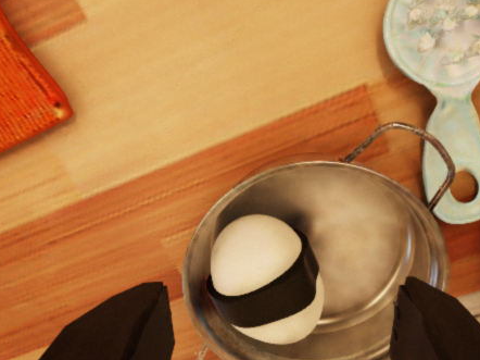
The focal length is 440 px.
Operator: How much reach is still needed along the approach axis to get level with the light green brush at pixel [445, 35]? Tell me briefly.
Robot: I'd say 6.4 cm.
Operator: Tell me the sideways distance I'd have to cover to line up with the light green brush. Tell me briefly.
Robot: Around 5.3 cm to the right.
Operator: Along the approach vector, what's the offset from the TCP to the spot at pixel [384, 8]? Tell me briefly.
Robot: 7.7 cm or so.
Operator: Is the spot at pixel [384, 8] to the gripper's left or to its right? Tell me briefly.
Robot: It's right for the spot at pixel [384, 8].
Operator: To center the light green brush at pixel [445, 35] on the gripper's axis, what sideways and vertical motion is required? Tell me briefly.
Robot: It's 5.3 cm to the right and 6.2 cm up.
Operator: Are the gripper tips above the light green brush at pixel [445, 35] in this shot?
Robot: No.
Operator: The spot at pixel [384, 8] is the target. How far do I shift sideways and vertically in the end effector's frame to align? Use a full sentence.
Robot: Move the gripper 3.5 cm to the right and 7.0 cm up.
